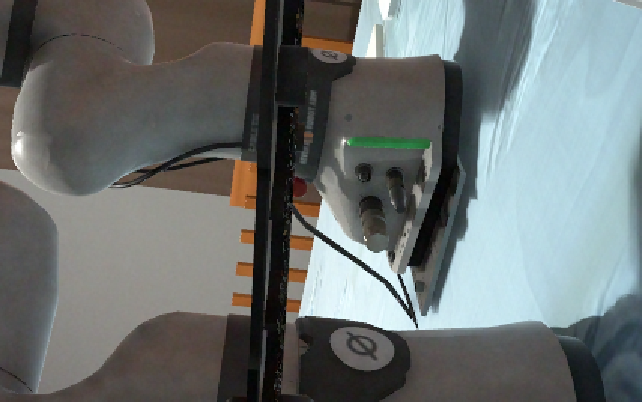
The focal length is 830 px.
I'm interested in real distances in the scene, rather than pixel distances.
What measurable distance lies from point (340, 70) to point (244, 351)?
412 mm

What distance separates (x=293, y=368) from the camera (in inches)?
16.54

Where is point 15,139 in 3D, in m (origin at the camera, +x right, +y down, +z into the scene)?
(-0.262, -0.053, 0.706)

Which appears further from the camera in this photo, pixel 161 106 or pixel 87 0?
pixel 87 0

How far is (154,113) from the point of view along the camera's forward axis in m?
0.74

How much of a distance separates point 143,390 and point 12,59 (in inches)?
19.33

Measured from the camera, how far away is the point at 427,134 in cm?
76.2

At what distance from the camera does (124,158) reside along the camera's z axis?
733 mm

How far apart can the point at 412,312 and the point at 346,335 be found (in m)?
0.48

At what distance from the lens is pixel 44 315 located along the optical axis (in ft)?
1.50

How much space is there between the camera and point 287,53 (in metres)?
0.12

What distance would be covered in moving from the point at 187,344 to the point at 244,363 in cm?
3.2

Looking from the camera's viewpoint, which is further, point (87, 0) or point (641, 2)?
point (87, 0)

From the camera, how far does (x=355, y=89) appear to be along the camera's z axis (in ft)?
2.54

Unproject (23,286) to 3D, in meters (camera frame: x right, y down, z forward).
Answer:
(-0.162, 0.046, 0.443)

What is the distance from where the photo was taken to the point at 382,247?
76.6 centimetres

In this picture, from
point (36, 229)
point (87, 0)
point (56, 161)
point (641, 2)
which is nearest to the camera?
point (641, 2)
